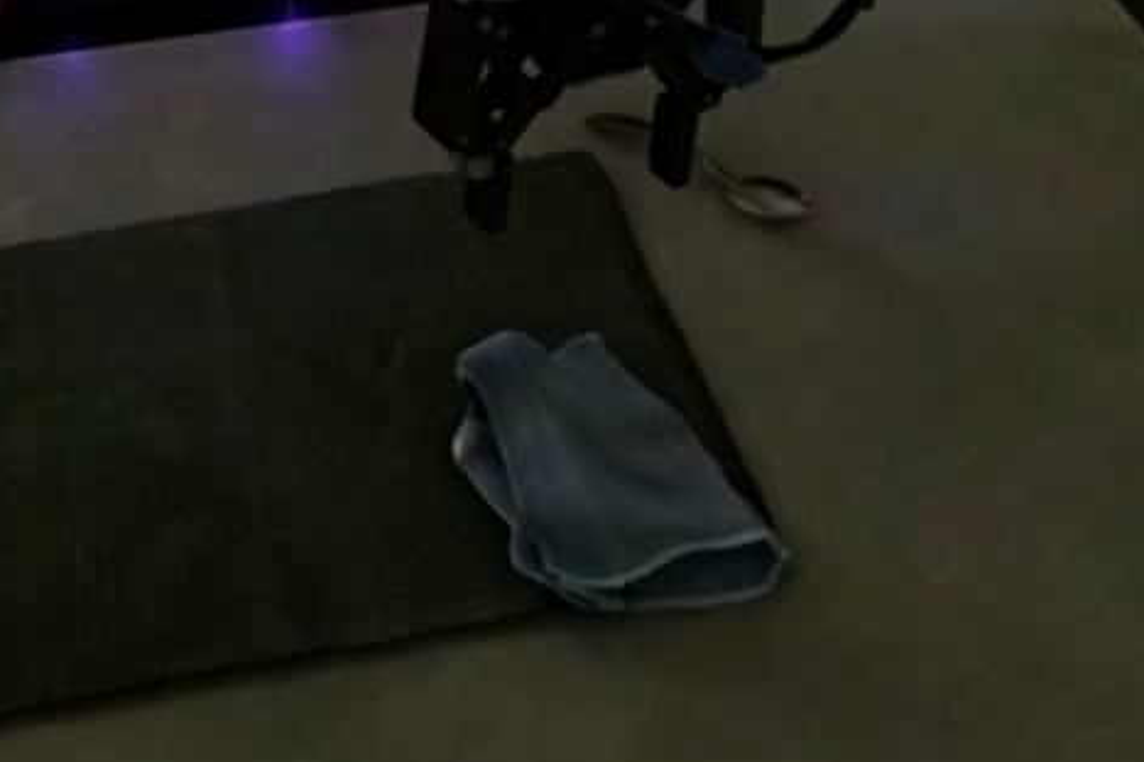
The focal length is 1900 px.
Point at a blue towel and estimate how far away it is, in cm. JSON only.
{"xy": [662, 530], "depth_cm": 77.6}
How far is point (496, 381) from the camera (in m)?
0.861
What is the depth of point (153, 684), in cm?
77.8
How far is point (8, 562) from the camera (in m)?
0.842
